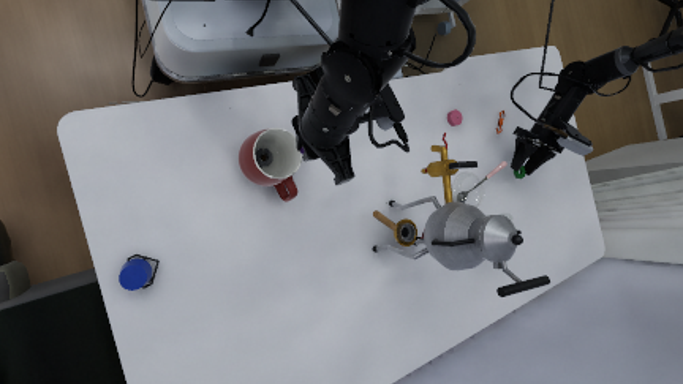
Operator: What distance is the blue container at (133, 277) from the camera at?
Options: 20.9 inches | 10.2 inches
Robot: 20.9 inches
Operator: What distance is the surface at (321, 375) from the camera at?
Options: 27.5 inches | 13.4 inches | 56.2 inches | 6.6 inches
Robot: 27.5 inches
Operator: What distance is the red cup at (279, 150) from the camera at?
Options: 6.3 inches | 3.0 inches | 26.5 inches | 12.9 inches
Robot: 26.5 inches
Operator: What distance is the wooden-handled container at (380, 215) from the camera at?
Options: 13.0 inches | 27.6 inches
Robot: 27.6 inches
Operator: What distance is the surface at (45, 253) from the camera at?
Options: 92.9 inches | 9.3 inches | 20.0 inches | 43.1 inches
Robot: 43.1 inches
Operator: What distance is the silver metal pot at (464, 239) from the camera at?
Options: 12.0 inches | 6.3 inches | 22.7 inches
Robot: 22.7 inches
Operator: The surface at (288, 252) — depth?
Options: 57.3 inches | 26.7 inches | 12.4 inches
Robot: 26.7 inches
